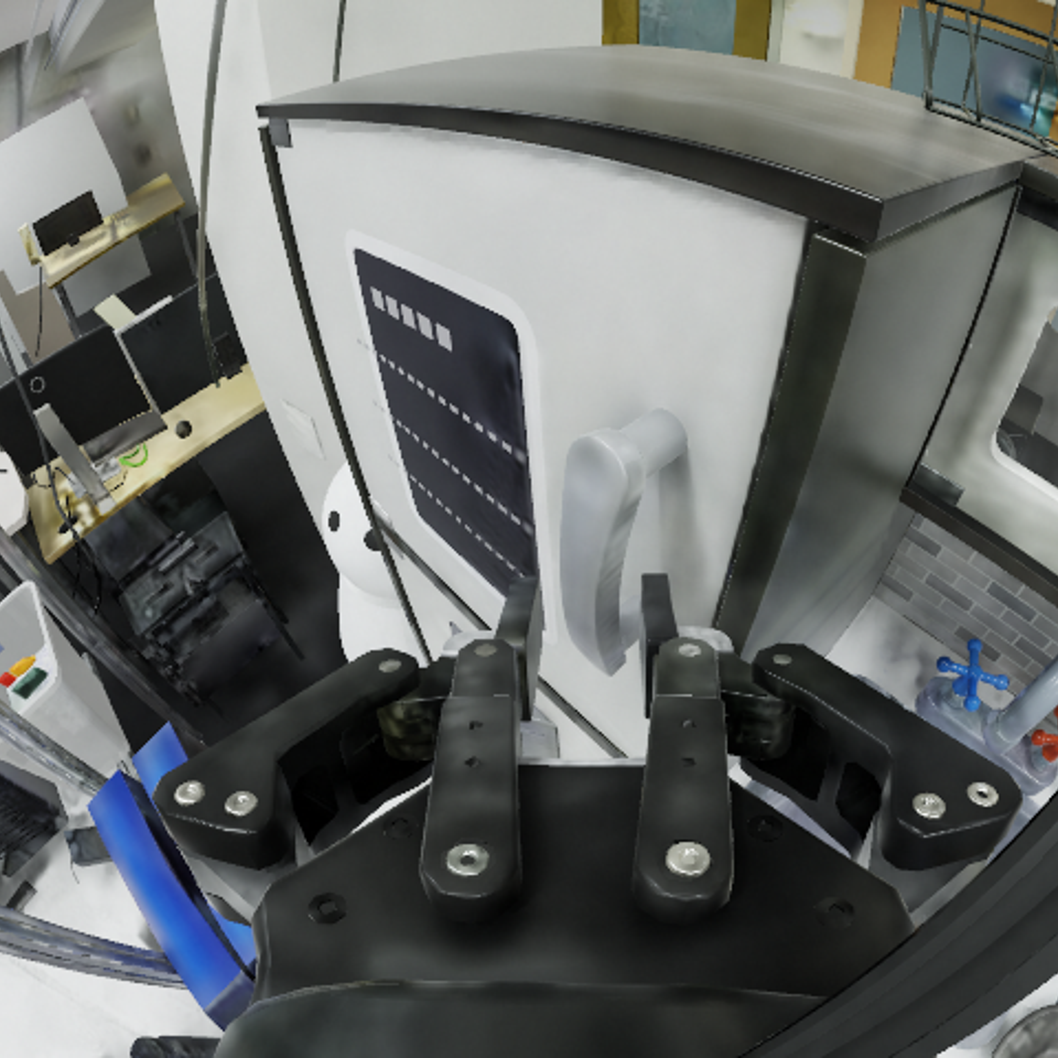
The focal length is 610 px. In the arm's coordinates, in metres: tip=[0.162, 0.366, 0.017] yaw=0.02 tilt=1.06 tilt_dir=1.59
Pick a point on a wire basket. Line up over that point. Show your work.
Wire basket: pixel (986, 16)
Where the gripper would land: (589, 629)
Gap right in the picture ≈ 0.166 m
Gap up in the picture ≈ 0.168 m
Picture right, in the arm's axes = (cos(yaw), sin(yaw)) = (cos(0.02), sin(0.02)) = (1.000, 0.020)
Picture up, in the arm's axes = (-sin(yaw), cos(yaw)) = (-0.020, 1.000)
Move = gap right × picture right + gap up × picture up = 0.166 × (1.000, 0.020) + 0.168 × (-0.020, 1.000) = (0.163, 0.171) m
New position = tip + move = (0.162, 0.366) + (0.163, 0.171) = (0.325, 0.537) m
Length of the move = √(0.163² + 0.171²) = 0.236 m
Lined up before the move (within 0.02 m)? 0.236 ≥ 0.02, so no
